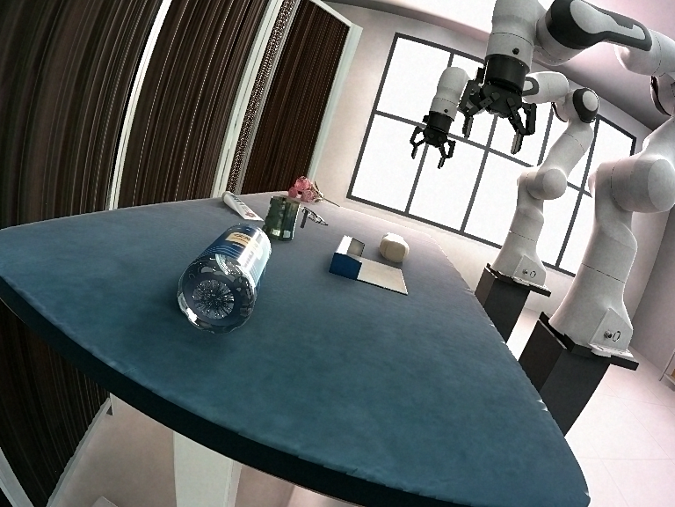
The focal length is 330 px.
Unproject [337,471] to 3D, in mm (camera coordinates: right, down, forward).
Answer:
(0, 134, 175)

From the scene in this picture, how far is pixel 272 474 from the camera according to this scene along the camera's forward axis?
18.6 centimetres

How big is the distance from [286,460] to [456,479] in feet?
0.378

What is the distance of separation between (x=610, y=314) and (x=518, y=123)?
0.397m

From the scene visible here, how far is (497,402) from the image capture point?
28.7cm

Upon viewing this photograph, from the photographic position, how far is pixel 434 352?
14.44 inches

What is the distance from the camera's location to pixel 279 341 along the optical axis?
0.302 m

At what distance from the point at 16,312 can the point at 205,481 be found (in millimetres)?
293

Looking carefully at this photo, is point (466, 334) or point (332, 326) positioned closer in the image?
point (332, 326)

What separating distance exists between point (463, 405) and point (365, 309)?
0.196m

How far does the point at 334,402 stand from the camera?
0.780 ft

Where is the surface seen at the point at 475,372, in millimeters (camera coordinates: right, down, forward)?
(156, 135, 340)

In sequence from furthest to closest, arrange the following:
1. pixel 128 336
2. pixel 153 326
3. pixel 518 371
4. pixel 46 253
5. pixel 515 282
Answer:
pixel 515 282, pixel 518 371, pixel 46 253, pixel 153 326, pixel 128 336

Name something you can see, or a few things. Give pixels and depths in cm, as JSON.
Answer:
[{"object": "drink bottle", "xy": [204, 290], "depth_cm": 26.1}, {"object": "pink flower bouquet", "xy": [303, 182], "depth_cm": 132.3}, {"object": "white toothpaste tube", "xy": [238, 206], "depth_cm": 79.4}, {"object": "yellow sauce bottle", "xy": [394, 248], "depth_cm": 75.0}, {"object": "metal cup", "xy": [285, 225], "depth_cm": 64.1}]

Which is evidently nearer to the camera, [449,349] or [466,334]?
[449,349]

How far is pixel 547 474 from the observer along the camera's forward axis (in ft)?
0.619

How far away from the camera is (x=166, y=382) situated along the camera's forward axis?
0.199 meters

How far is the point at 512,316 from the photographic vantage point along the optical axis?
0.996 meters
